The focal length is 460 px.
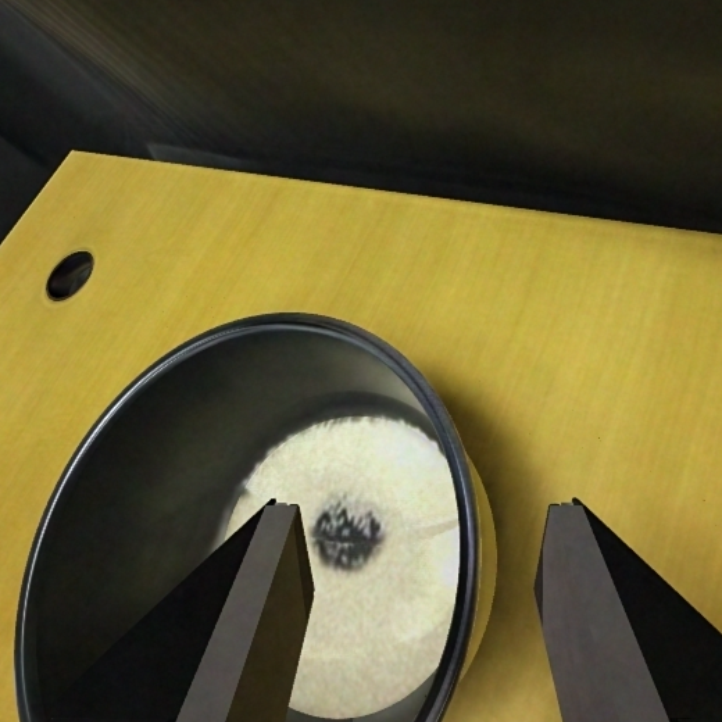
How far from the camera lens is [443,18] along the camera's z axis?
0.200 meters

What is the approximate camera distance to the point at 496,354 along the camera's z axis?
0.280m

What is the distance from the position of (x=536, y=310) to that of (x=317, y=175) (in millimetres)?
341

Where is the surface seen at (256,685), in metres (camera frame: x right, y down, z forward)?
(-0.013, 0.047, 0.068)

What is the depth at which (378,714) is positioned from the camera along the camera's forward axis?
22.6 cm

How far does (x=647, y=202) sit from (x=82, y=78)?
699 millimetres

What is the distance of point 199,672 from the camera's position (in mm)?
64

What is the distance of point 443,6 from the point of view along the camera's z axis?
19.3cm

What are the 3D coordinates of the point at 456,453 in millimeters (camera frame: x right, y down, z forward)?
(39, 34, 159)

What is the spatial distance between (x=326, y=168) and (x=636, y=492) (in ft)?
1.405

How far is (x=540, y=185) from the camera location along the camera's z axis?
34.1cm

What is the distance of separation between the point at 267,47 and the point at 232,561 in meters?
0.329

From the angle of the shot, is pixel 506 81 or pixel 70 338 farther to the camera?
pixel 70 338

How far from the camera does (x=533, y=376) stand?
0.864 feet

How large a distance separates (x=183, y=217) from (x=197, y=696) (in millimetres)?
472

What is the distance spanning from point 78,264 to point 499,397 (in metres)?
0.472

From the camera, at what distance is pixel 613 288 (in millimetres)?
263

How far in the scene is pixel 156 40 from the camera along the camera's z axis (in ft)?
1.229

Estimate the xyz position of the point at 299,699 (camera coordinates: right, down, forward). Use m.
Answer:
(-0.025, 0.181, 0.246)
